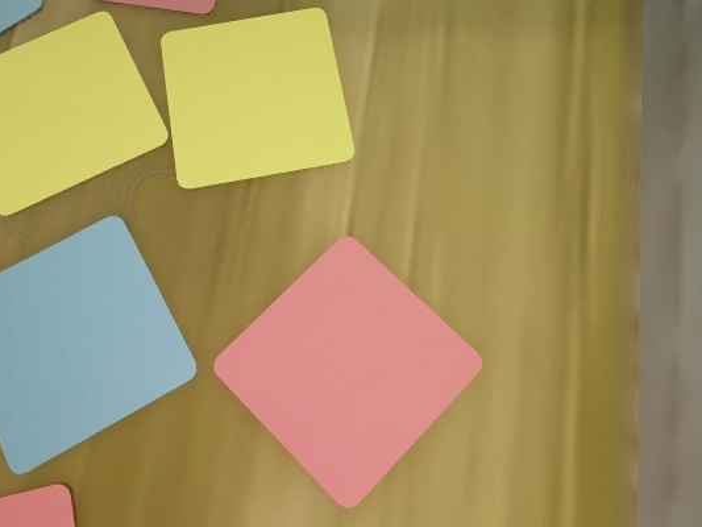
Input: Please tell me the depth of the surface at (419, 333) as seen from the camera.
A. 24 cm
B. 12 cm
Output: A.
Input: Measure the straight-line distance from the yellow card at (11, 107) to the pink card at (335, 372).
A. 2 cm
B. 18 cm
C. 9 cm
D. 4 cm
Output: B.
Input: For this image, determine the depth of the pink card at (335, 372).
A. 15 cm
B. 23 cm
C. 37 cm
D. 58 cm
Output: B.
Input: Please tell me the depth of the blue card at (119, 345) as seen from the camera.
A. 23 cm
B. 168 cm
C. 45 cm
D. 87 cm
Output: A.
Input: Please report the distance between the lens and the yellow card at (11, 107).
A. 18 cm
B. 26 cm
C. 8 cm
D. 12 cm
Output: B.
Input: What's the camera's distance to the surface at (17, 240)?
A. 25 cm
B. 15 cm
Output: A.
